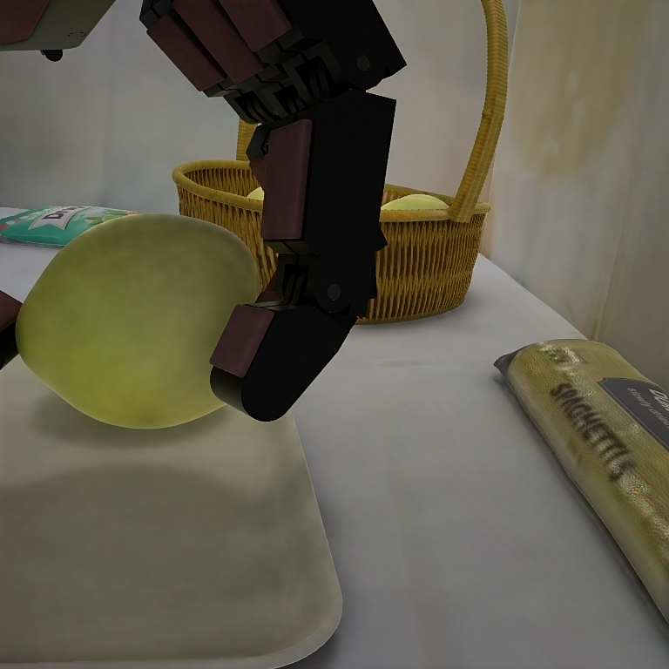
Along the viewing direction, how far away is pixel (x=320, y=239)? 199 mm
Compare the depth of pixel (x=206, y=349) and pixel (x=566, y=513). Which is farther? pixel (x=566, y=513)
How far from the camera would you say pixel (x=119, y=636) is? 217 mm
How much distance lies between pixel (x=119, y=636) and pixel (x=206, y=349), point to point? 85 mm
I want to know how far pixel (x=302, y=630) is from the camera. 223 mm
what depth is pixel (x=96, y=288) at 243 mm
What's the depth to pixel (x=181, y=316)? 244 mm
